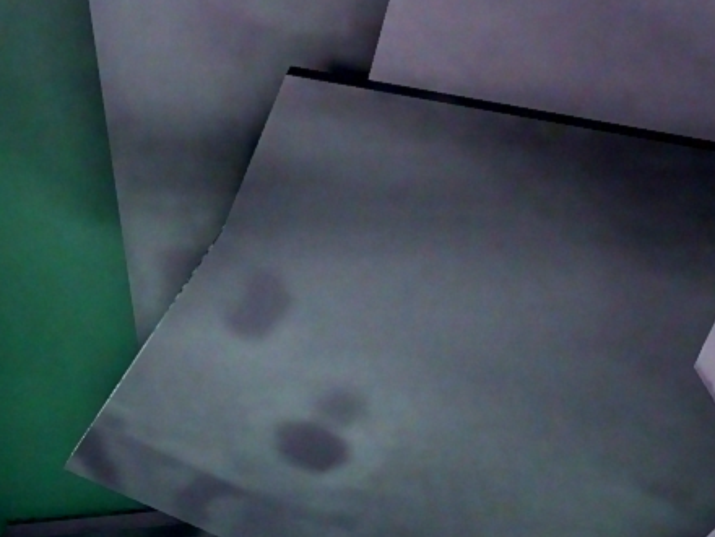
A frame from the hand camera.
Taking depth into account, what's the distance between the grey polygonal slab seen at column 541, row 449 and point column 584, row 233?

about 1.2 inches

Estimate depth: the grey polygonal slab seen at column 541, row 449.

about 4.1 inches

how about point column 663, row 197, is it farther than 2 inches from the camera
(Y/N)

Y

Tell me the distance from the viewpoint to point column 714, row 70.

about 3.1 inches

In the actual world, point column 385, row 192 is how far from point column 663, row 197?

about 1.1 inches

What's the range from the camera to point column 403, row 158?

about 3.3 inches

